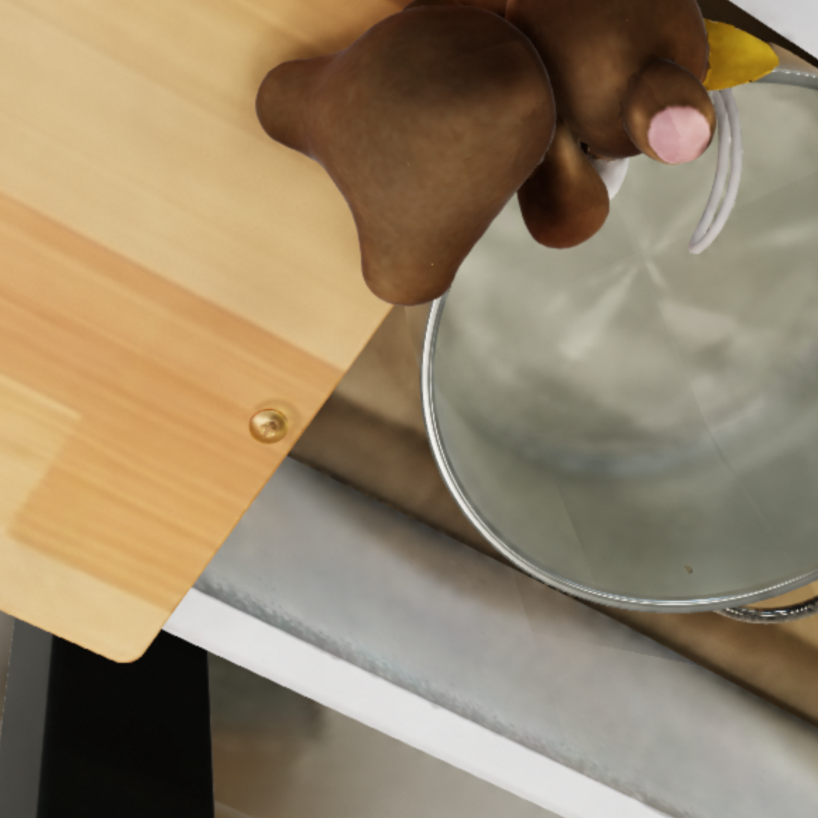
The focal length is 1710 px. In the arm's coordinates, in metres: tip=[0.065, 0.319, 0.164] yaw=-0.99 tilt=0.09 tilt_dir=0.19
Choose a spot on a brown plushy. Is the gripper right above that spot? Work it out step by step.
Brown plushy: pixel (580, 3)
Spot straight below the gripper: (110, 45)
Offset right in the image ≈ 0.066 m
Offset up in the image ≈ 0.015 m
Image right, in the arm's axes = (cos(yaw), sin(yaw)) = (cos(-0.99), sin(-0.99)) = (0.549, -0.836)
Image up, in the arm's axes = (-sin(yaw), cos(yaw)) = (0.836, 0.549)
Move = offset right × image right + offset up × image up = 0.066 × (0.549, -0.836) + 0.015 × (0.836, 0.549) = (0.049, -0.047) m
Goal = tip + move = (0.065, 0.319) + (0.049, -0.047) = (0.114, 0.272) m
Distance to move = √(0.049² + (-0.047)²) = 0.068 m
Lined up (within 0.02 m)? 0.068 ≥ 0.02, so no
